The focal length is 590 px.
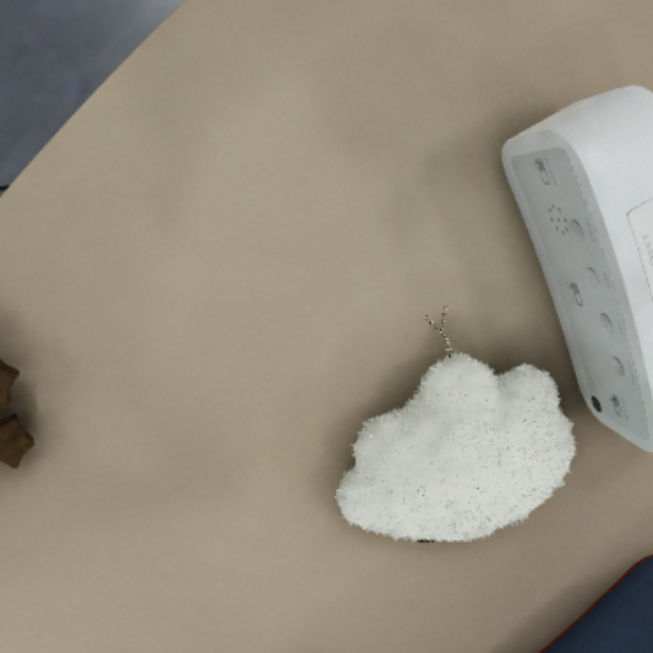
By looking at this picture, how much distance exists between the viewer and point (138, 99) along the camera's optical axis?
21.6 cm

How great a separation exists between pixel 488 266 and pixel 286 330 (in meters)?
0.09

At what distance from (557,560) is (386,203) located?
20.7 centimetres

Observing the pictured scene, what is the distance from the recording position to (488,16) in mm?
232

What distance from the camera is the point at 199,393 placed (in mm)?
241

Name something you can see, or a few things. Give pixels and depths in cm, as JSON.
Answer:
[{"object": "white digital clock", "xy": [590, 249], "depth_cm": 20.3}]

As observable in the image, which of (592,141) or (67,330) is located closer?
(592,141)

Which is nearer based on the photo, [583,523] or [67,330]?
[67,330]

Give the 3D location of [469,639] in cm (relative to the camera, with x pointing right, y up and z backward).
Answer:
(8.5, -16.9, -28.9)

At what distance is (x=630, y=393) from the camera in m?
0.22

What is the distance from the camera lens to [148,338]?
0.23 metres

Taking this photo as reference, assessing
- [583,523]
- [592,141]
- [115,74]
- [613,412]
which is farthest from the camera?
[583,523]

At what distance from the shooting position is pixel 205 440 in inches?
9.67

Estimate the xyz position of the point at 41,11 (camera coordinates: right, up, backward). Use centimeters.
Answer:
(-54.5, 63.2, -95.7)

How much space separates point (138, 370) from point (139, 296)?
0.103ft

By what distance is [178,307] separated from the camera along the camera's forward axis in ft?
0.77

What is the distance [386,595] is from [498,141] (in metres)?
0.22

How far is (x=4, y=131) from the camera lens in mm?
991
